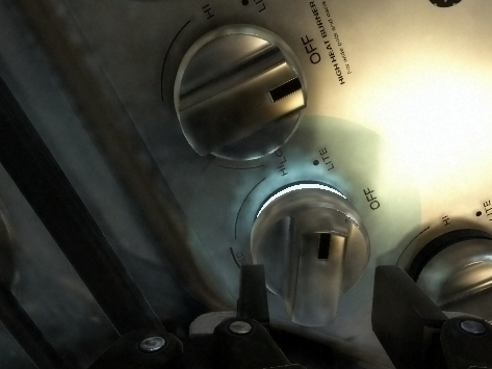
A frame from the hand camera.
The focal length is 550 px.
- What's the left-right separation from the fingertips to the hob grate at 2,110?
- 96mm to the left
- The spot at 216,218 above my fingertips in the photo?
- yes
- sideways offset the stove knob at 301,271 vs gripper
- 3mm to the left
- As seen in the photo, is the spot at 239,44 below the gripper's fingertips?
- no
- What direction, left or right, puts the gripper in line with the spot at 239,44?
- left
